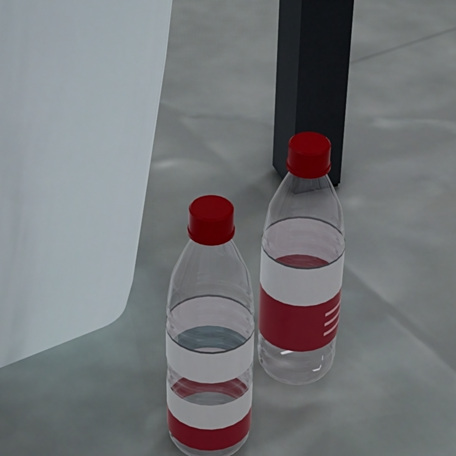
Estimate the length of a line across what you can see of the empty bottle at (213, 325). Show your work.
Physical span ≈ 6.4 cm
Endpoints: (165, 325), (254, 325)
Apparent span = 254 - 165 = 89 px
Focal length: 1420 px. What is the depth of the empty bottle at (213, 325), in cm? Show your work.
Distance from the camera = focal length · physical span / apparent span = 1420 · 6.4 / 89 = 102.1 cm
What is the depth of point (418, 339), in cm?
119.6
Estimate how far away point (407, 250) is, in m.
1.295
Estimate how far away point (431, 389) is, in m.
1.146
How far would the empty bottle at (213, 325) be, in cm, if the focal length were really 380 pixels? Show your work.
Distance from the camera = focal length · physical span / apparent span = 380 · 6.4 / 89 = 27.3 cm
